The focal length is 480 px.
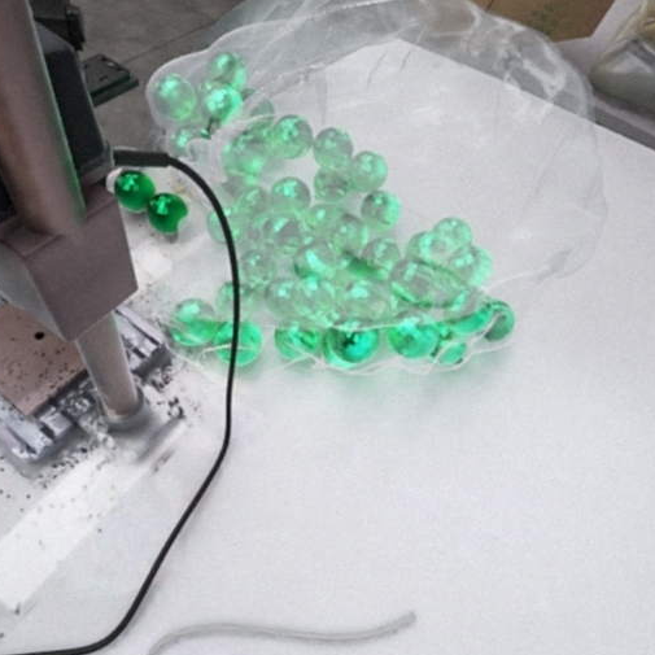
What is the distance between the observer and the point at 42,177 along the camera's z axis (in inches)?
7.56

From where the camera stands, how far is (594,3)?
2.870 feet

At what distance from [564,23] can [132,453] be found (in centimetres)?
106.0

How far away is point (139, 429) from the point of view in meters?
0.444

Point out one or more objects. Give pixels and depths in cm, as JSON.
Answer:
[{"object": "green ball", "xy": [175, 209], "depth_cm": 56.2}]

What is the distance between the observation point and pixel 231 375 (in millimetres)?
440

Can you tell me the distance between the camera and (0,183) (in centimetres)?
19.8

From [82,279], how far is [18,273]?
29 mm

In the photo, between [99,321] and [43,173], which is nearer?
[43,173]

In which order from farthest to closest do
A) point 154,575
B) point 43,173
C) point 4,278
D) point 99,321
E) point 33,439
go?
1. point 33,439
2. point 154,575
3. point 99,321
4. point 4,278
5. point 43,173

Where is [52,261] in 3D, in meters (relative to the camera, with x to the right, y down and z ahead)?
(-0.133, -0.032, 0.225)

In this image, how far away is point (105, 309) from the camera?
28.4 cm

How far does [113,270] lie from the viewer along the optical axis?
10.59 inches

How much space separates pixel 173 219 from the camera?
1.846ft

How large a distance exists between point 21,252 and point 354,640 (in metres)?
0.385

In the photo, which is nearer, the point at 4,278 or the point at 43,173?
the point at 43,173

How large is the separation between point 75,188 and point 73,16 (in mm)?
540

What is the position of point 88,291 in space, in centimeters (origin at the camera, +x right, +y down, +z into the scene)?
(-13.4, -2.0, 26.1)
